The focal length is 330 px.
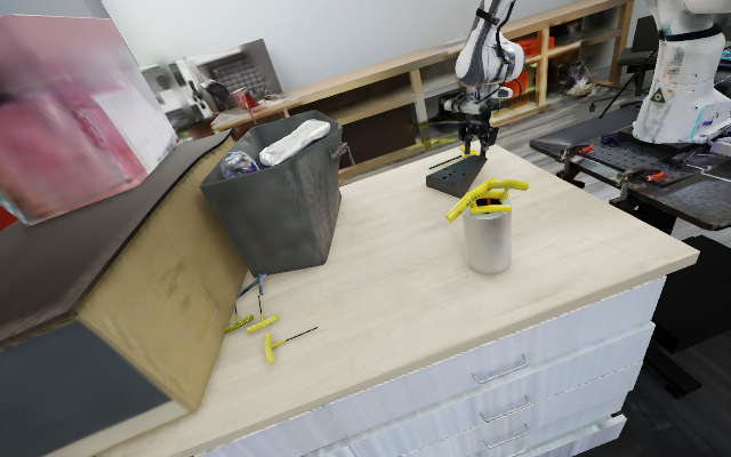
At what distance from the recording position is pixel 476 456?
3.015 feet

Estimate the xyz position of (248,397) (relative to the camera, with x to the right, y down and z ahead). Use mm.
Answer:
(-229, 329, 641)

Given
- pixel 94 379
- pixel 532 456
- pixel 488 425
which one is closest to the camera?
pixel 94 379

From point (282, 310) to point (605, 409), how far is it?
0.985 meters

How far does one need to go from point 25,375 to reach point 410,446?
735mm

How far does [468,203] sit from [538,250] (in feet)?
0.801

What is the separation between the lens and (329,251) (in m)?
0.960

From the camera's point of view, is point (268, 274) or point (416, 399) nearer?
point (416, 399)

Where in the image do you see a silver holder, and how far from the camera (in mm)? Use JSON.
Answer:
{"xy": [483, 249], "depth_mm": 700}

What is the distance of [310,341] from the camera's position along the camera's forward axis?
2.344 feet

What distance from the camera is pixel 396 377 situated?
0.628m

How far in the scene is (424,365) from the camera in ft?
2.062

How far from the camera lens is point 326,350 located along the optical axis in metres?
0.685

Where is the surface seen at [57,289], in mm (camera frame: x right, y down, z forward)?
(-466, 93, 497)

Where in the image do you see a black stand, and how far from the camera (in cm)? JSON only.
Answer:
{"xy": [450, 181], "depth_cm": 102.3}

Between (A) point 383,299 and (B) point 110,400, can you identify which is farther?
(A) point 383,299

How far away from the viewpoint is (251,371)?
687mm

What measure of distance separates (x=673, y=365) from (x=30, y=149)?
202.3 cm

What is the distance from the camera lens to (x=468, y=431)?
2.627ft

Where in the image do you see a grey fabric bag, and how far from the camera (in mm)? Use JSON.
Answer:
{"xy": [290, 230], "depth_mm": 855}

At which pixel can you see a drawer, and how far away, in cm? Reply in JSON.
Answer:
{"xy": [434, 423], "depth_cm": 74.4}
